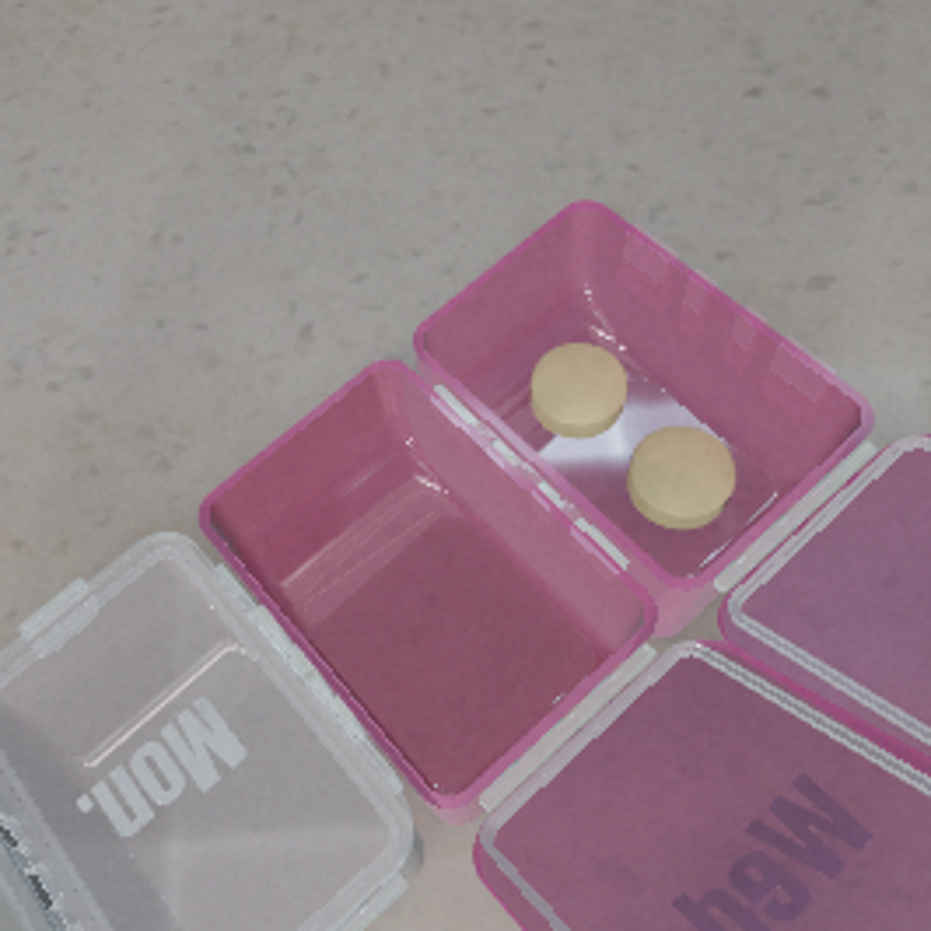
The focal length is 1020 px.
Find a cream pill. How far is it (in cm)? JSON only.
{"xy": [684, 463], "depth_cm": 10.9}
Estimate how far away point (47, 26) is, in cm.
17.2
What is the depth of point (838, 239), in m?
0.130
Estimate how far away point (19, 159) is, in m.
0.159
